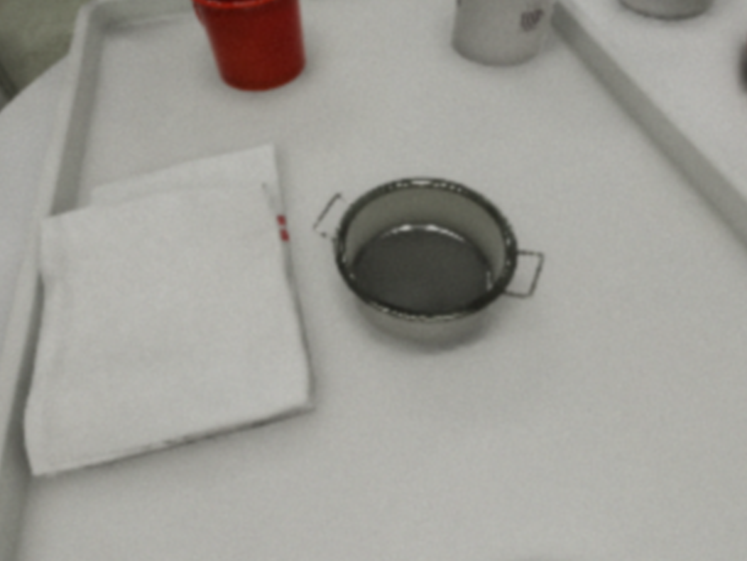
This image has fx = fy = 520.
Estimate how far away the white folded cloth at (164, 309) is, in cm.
28.8
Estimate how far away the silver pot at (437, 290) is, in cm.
30.4
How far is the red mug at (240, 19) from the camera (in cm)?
40.8
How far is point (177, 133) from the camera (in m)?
0.417
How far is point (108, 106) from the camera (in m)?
0.448
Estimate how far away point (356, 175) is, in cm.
37.4
